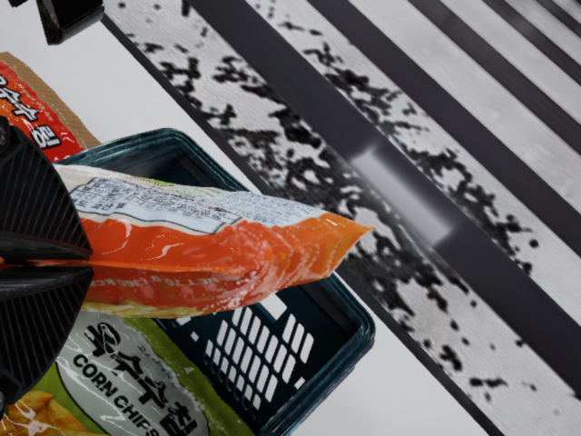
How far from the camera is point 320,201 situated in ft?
6.888

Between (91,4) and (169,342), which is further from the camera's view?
(169,342)

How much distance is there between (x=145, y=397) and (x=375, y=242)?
1.688 m

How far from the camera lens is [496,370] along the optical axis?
77.44 inches

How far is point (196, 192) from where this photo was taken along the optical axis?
1.043 ft

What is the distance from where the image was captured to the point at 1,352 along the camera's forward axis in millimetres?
148

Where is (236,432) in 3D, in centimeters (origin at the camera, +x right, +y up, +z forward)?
(-3.9, -15.6, 49.5)

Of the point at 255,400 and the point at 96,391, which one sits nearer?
the point at 96,391

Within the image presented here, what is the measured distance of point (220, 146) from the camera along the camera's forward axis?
2.039 m

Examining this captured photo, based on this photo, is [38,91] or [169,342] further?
[38,91]

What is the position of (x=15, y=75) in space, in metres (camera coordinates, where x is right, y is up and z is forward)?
(-0.244, 0.126, 0.606)

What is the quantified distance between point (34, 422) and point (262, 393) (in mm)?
164

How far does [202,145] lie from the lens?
29.51 inches

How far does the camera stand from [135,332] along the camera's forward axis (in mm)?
492

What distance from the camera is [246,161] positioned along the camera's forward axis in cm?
205.4

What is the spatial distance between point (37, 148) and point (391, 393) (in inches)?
20.80

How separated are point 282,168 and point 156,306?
75.21 inches
